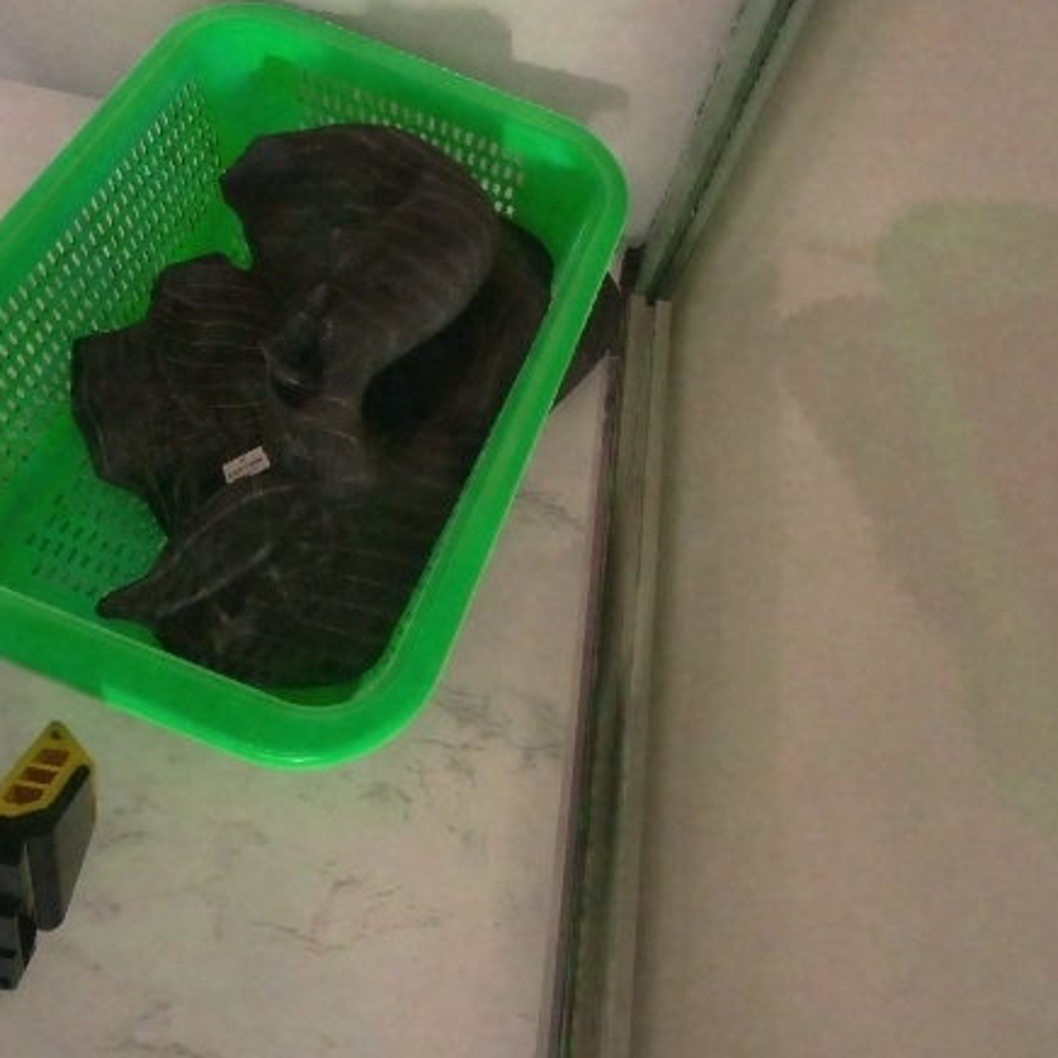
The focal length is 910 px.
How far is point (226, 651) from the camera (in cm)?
40.0
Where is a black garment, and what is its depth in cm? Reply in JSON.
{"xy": [367, 377], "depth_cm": 40.5}
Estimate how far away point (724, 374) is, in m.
0.511
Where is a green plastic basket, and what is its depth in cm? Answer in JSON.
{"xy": [583, 224], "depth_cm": 49.9}
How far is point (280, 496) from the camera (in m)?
0.397
